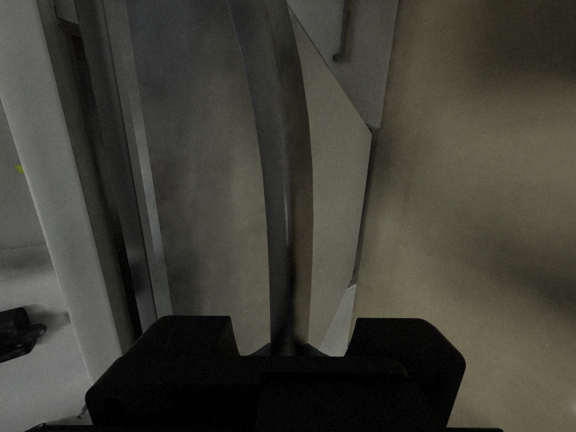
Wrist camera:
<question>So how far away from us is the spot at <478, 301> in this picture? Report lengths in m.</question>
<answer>0.541 m.</answer>
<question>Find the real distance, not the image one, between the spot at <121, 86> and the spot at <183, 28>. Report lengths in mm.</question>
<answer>44 mm.</answer>
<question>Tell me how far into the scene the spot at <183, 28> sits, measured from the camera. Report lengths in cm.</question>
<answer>9.0 cm.</answer>
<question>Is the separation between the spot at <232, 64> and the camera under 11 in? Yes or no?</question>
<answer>Yes.</answer>
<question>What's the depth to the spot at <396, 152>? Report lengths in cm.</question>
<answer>67.4 cm.</answer>
